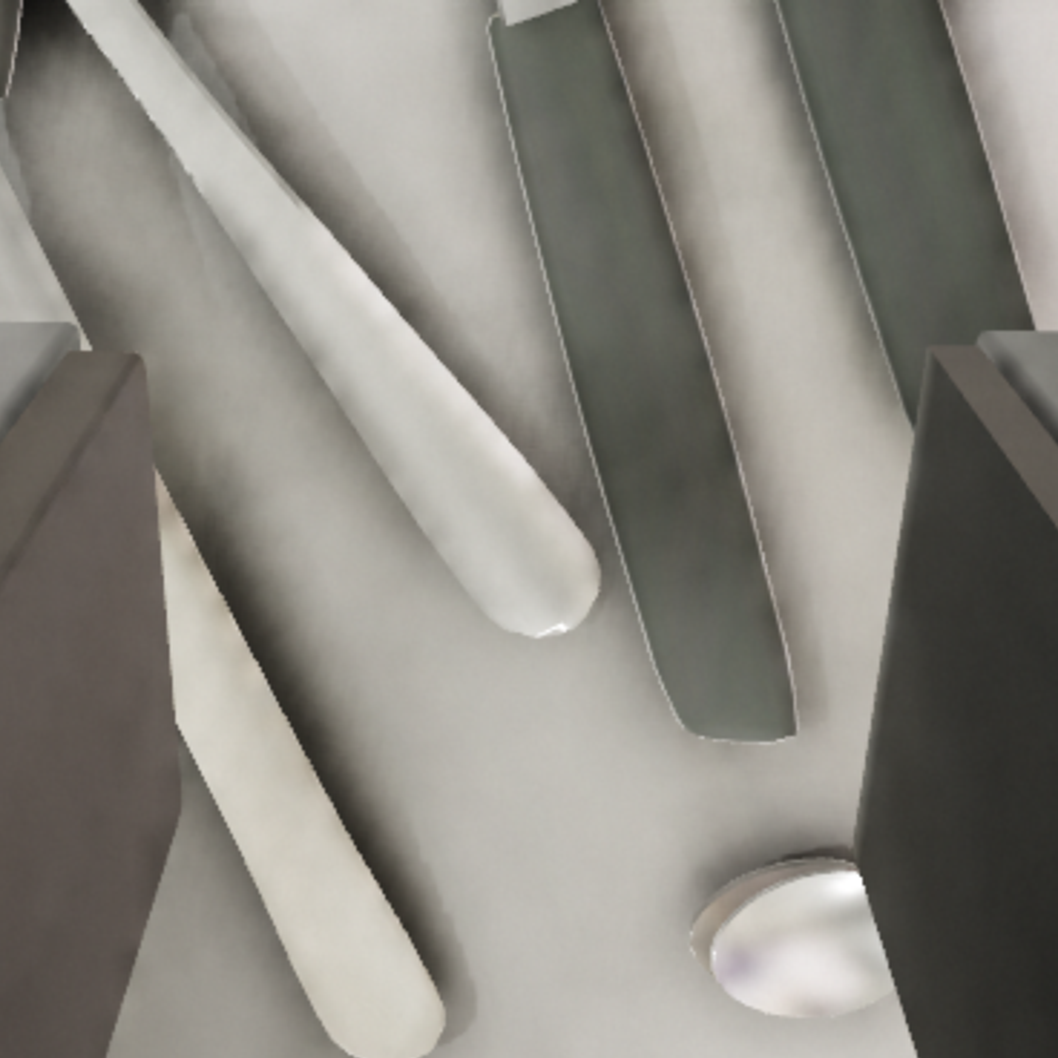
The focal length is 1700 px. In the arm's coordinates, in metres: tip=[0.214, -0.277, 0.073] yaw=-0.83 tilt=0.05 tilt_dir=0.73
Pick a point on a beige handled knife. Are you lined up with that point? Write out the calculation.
Beige handled knife: pixel (334, 909)
Going straight down, the gripper lands at: (507, 142)
Gap right in the image ≈ -0.021 m
Gap up in the image ≈ -0.103 m
Image right, in the arm's axes = (cos(yaw), sin(yaw)) = (cos(-0.83), sin(-0.83)) = (0.675, -0.738)
Image up, in the arm's axes = (-sin(yaw), cos(yaw)) = (0.738, 0.675)
Move = gap right × image right + gap up × image up = -0.021 × (0.675, -0.738) + (-0.103) × (0.738, 0.675) = (-0.090, -0.054) m
Target = tip + move = (0.214, -0.277) + (-0.090, -0.054) = (0.124, -0.331) m
Length of the move = √((-0.090)² + (-0.054)²) = 0.105 m
Lined up (within 0.02 m)? 0.105 ≥ 0.02, so no
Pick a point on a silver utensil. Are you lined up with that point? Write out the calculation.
Silver utensil: pixel (355, 337)
Going straight down, the gripper lands at: (507, 142)
Gap right in the image ≈ -0.017 m
Gap up in the image ≈ -0.022 m
Image right, in the arm's axes = (cos(yaw), sin(yaw)) = (cos(-0.83), sin(-0.83)) = (0.675, -0.738)
Image up, in the arm's axes = (-sin(yaw), cos(yaw)) = (0.738, 0.675)
Move = gap right × image right + gap up × image up = -0.017 × (0.675, -0.738) + (-0.022) × (0.738, 0.675) = (-0.028, -0.002) m
Target = tip + move = (0.214, -0.277) + (-0.028, -0.002) = (0.186, -0.279) m
Length of the move = √((-0.028)² + (-0.002)²) = 0.028 m
Lined up (within 0.02 m)? 0.028 ≥ 0.02, so no
